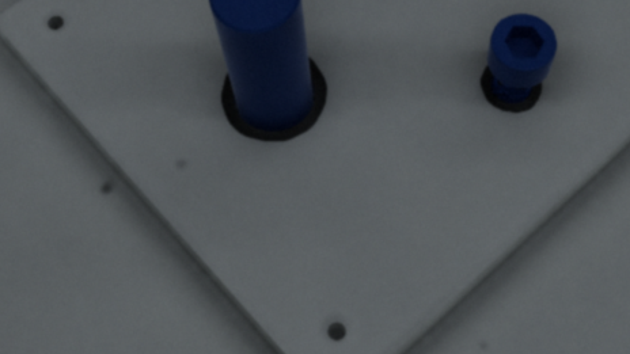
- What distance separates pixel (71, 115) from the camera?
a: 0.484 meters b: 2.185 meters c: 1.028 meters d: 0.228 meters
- d
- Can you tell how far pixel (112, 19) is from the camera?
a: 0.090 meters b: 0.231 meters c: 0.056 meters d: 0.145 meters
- b
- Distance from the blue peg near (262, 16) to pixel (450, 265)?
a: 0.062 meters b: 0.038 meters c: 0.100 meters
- a
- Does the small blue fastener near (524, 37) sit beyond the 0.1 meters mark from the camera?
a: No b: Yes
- b
